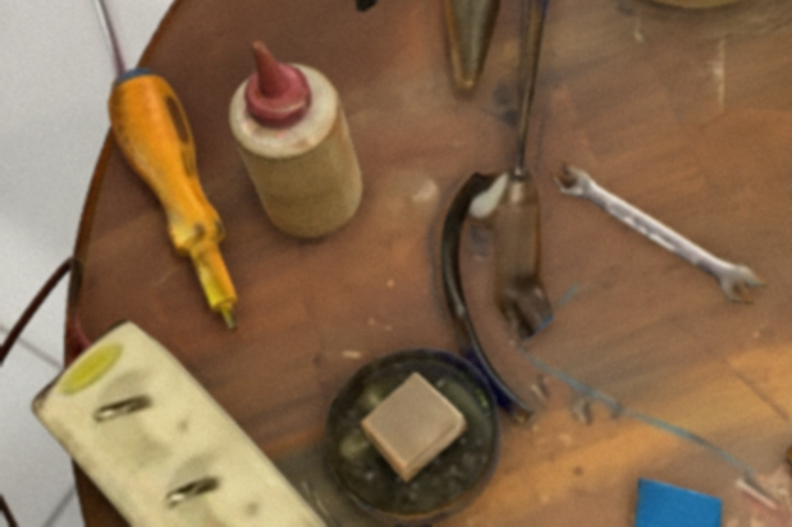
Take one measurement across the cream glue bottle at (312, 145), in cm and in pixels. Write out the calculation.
Real size ≈ 4.2 cm
Edge pixels: (246, 168), (349, 134)
Apparent size = sqrt((349 - 246)^2 + (168 - 134)^2) = 108 px
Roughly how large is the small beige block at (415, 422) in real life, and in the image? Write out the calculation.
Real size ≈ 3.1 cm
Edge pixels: (381, 453), (443, 398)
Apparent size = sqrt((443 - 381)^2 + (453 - 398)^2) = 83 px
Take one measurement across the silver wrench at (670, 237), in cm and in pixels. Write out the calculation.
Real size ≈ 8.9 cm
Edge pixels: (564, 168), (744, 285)
Apparent size = sqrt((744 - 564)^2 + (285 - 168)^2) = 215 px
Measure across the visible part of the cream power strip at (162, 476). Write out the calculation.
Real size ≈ 5.5 cm
Edge pixels: (121, 515), (229, 416)
Apparent size = sqrt((229 - 121)^2 + (515 - 416)^2) = 147 px
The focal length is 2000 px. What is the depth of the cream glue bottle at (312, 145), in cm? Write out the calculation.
Distance = focal length * real size / apparent size = 2000 * 4.2 / 108 = 77.8 cm
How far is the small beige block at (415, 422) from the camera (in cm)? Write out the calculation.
Distance = focal length * real size / apparent size = 2000 * 3.1 / 83 = 74.7 cm
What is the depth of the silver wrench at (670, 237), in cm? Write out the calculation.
Distance = focal length * real size / apparent size = 2000 * 8.9 / 215 = 82.8 cm
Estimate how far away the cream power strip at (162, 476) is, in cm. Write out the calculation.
Distance = focal length * real size / apparent size = 2000 * 5.5 / 147 = 74.8 cm
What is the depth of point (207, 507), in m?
0.740
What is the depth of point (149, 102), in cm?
82.6
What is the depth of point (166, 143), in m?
0.821
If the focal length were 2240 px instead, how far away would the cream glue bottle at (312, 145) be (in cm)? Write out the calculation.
Distance = focal length * real size / apparent size = 2240 * 4.2 / 108 = 87.1 cm
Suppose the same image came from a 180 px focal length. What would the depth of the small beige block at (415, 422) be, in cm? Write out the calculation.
Distance = focal length * real size / apparent size = 180 * 3.1 / 83 = 6.7 cm
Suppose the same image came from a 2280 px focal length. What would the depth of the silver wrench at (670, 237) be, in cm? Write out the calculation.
Distance = focal length * real size / apparent size = 2280 * 8.9 / 215 = 94.4 cm
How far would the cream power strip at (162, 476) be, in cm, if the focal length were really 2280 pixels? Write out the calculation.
Distance = focal length * real size / apparent size = 2280 * 5.5 / 147 = 85.3 cm
